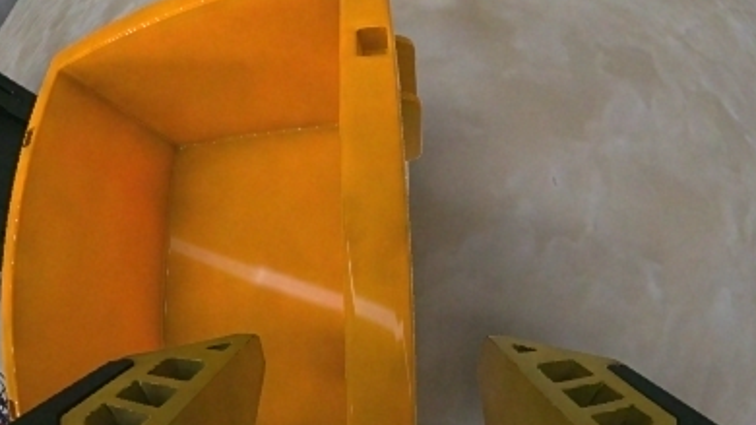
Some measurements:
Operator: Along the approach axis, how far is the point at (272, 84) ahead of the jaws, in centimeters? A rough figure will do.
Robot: 5 cm
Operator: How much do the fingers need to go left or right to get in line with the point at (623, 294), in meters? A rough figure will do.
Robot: right: 0.10 m
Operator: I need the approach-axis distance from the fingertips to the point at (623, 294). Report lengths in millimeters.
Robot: 21 mm
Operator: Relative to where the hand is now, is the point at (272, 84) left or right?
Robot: left
